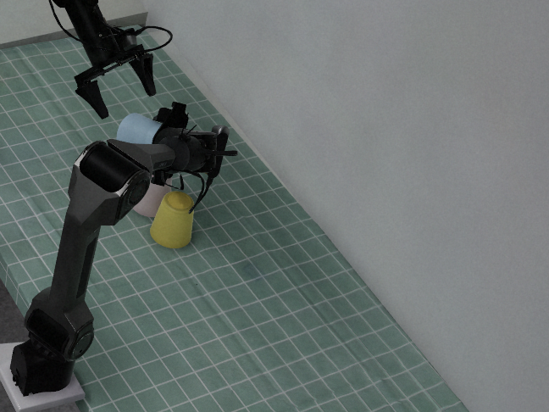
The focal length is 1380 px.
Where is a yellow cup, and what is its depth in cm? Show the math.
Location: (176, 220)
Endpoints: (165, 246), (186, 194)
Size in pixels = √((186 - 165)² + (246 - 194)²) = 56 px
Actual size ≈ 10.2 cm
Distance from the camera = focal length · actual size / size in pixels = 1380 · 10.2 / 56 = 251.4 cm
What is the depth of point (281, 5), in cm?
260.6
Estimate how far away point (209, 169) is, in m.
2.183
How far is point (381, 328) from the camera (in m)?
2.429
